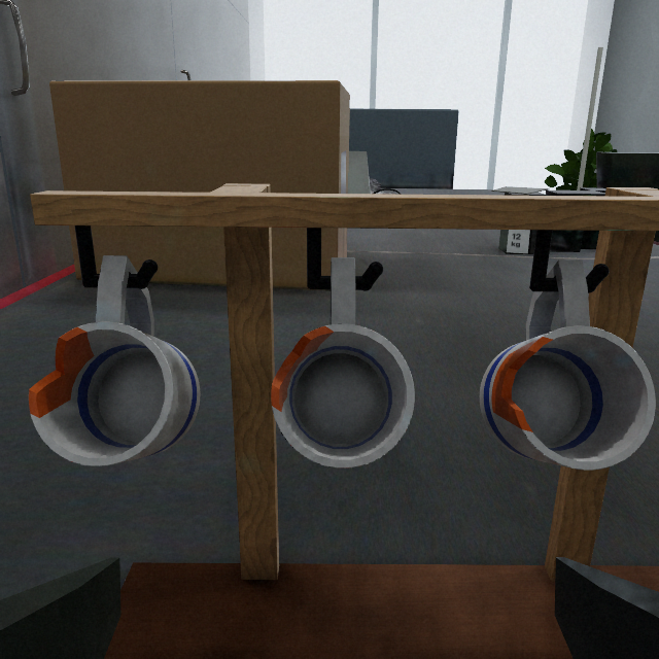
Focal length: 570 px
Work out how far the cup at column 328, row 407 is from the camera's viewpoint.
27.1 cm
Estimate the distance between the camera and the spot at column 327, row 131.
92.6 cm
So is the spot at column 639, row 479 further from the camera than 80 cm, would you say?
Nope
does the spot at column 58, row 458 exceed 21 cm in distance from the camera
Yep
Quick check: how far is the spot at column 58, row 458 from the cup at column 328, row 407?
32.4 cm
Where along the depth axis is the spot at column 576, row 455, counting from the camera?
23.4 cm
